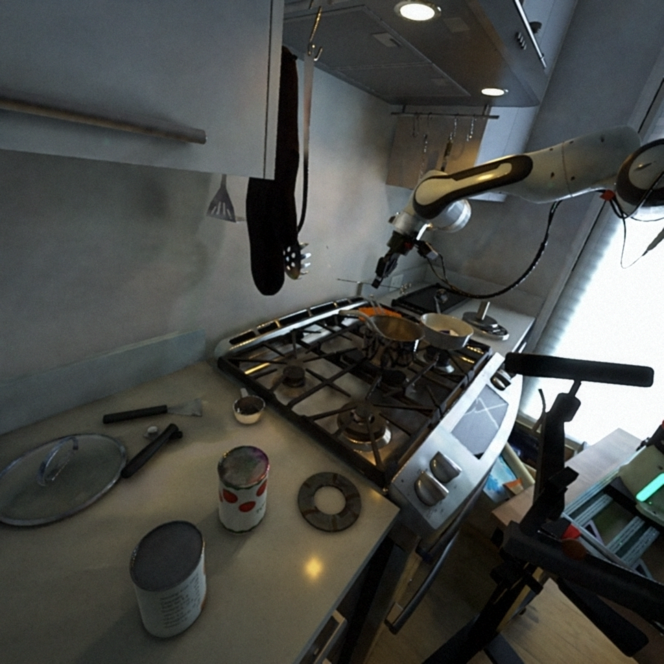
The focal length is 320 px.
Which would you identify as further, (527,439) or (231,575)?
(527,439)

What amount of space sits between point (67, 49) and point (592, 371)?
0.648 m

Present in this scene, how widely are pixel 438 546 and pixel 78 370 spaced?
0.827 metres

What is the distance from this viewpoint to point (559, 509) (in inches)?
13.00

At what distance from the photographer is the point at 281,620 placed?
41.7 cm

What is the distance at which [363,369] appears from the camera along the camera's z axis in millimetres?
1012

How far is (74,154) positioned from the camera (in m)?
0.309

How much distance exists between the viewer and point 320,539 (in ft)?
1.694

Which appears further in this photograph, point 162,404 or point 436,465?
point 162,404

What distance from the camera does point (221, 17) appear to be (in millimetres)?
359

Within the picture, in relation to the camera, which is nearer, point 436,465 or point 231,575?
point 231,575

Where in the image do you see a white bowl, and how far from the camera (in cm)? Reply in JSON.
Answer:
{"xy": [452, 323], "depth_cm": 117.9}

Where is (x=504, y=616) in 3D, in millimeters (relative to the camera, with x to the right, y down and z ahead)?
(502, 828, 938)

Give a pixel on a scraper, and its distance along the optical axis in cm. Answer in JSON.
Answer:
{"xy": [196, 409], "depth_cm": 73.2}

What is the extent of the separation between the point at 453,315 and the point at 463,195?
86.6 cm

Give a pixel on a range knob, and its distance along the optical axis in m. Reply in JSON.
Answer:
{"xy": [447, 467], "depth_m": 0.639}

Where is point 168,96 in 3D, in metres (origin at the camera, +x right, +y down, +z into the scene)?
(-0.176, -0.255, 0.350)

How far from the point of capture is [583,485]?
28.45 inches

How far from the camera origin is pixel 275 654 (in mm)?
388

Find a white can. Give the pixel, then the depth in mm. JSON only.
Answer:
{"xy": [177, 569], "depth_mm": 360}

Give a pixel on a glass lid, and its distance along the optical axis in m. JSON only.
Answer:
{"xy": [55, 493], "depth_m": 0.502}

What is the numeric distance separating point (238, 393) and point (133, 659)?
1.608 feet
